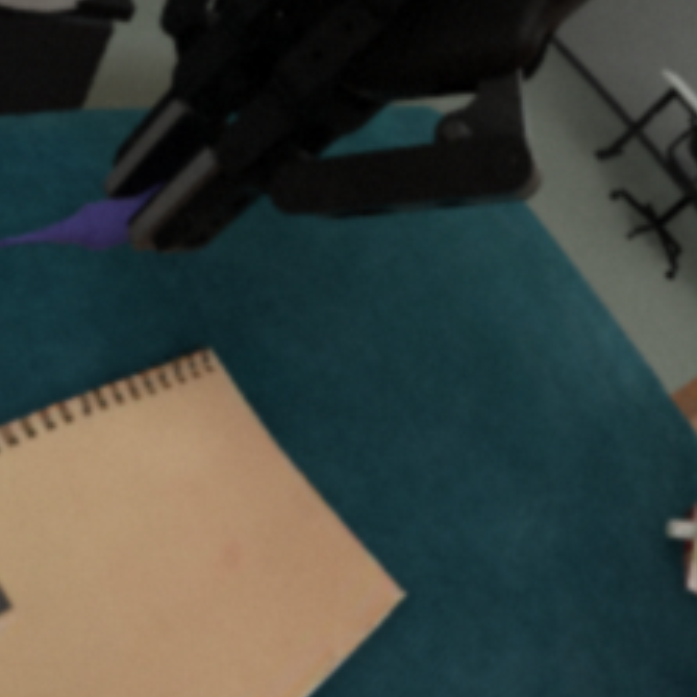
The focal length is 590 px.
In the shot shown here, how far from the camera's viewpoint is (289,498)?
0.852ft

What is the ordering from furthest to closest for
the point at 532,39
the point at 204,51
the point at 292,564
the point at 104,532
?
the point at 292,564, the point at 104,532, the point at 204,51, the point at 532,39

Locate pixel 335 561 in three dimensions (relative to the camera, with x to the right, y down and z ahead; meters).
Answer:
(-0.006, 0.096, 0.255)

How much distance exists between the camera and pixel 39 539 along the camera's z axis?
18.6 cm

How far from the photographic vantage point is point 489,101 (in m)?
0.115

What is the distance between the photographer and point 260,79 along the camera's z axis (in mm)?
148

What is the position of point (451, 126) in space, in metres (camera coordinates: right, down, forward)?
(0.021, -0.045, 0.112)

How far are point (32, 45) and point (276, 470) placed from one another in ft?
1.057

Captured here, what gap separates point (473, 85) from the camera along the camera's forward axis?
0.124m

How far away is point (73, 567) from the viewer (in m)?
0.188

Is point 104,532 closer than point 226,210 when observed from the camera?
No

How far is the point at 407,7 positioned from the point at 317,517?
0.216 meters

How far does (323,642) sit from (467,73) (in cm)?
22.1

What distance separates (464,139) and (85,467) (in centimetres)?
18.2

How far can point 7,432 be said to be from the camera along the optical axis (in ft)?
0.646

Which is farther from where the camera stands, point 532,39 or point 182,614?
point 182,614

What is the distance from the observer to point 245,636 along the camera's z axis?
0.213m
